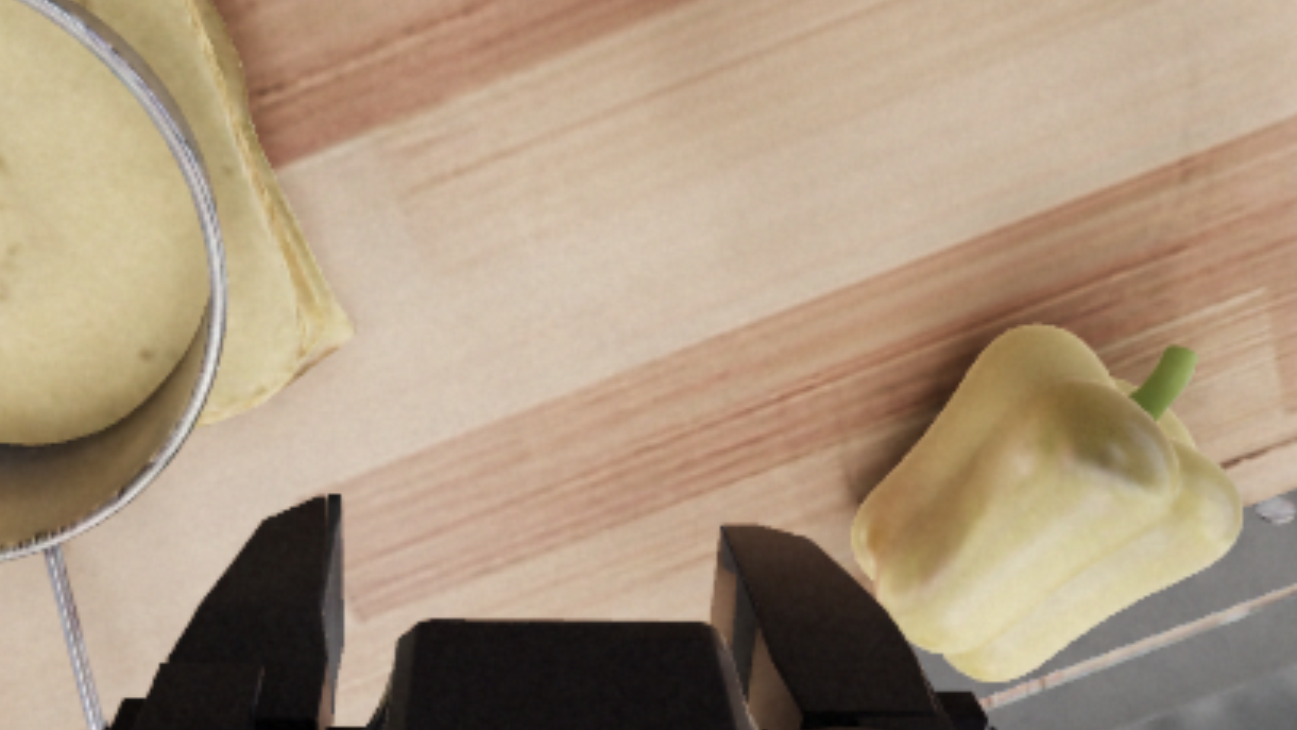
<question>How wide is the yellow bell pepper where the fingers would close on it, in mm? Just the number.</question>
<answer>60</answer>
